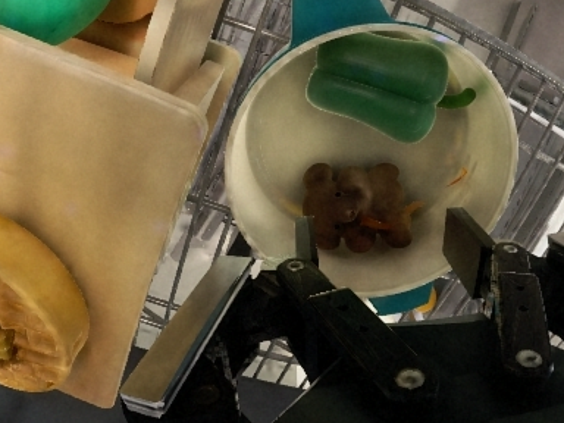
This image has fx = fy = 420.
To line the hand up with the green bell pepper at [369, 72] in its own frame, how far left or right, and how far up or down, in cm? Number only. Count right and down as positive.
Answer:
[-0.5, -6.4]
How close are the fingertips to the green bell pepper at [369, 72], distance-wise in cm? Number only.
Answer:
6.5
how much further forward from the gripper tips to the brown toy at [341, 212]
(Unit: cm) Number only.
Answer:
3.1
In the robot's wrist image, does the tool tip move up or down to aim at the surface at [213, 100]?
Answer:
up
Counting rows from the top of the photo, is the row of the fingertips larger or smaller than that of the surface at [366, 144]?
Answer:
larger
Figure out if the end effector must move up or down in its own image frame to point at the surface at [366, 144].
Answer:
up
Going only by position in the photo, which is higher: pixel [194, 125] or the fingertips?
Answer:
pixel [194, 125]
